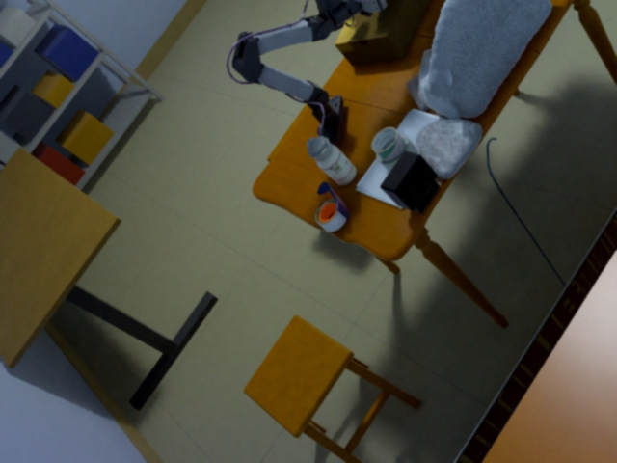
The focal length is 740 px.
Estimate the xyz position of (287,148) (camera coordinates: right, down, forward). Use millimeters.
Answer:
(-72, -291, 2565)

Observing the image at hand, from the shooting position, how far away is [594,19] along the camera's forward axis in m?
2.312

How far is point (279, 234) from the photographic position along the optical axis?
11.720ft

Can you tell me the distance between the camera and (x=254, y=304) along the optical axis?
341.5 centimetres

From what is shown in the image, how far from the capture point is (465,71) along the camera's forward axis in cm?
200.1

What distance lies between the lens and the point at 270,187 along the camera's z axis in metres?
2.507

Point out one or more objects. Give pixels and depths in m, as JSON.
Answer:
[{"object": "bubble wrap", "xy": [452, 144], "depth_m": 2.025}, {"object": "stool", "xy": [290, 364], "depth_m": 2.447}, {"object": "white bottle", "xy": [341, 164], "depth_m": 2.214}, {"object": "clear tape roll", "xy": [400, 144], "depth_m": 2.099}, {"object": "small black speaker", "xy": [415, 193], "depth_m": 1.969}]

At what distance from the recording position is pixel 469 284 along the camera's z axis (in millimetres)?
2341

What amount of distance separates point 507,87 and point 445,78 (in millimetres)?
211

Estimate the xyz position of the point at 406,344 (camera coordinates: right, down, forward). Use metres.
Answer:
(0.369, 0.427, 2.770)

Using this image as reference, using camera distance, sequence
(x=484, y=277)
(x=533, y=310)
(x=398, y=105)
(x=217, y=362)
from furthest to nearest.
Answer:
1. (x=217, y=362)
2. (x=484, y=277)
3. (x=533, y=310)
4. (x=398, y=105)

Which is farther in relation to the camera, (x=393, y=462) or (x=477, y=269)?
(x=477, y=269)

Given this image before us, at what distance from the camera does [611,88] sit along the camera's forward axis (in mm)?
2808

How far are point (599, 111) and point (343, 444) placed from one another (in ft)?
5.173

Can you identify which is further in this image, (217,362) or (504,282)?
(217,362)

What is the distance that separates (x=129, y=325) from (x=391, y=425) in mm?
1361

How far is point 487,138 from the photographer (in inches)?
120.71

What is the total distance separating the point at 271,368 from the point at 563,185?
49.61 inches
